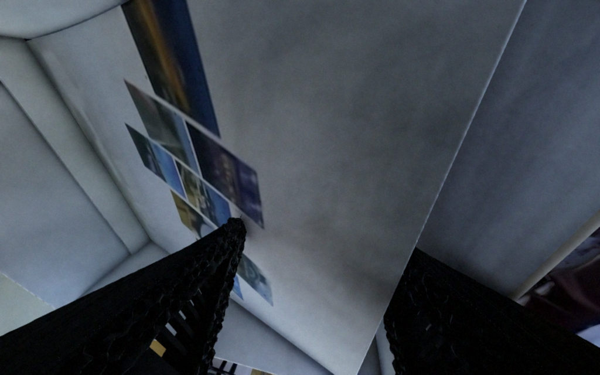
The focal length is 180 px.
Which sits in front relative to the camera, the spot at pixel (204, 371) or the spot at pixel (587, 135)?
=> the spot at pixel (587, 135)
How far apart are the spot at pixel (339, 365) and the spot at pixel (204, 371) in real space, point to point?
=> approx. 8.7 cm
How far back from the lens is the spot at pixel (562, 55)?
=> approx. 3.8 cm
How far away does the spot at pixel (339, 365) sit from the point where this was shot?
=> approx. 11.2 cm
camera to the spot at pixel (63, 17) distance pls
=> approx. 9.4 cm
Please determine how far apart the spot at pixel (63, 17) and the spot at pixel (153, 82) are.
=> approx. 6.3 cm
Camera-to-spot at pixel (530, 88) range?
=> approx. 4.4 cm
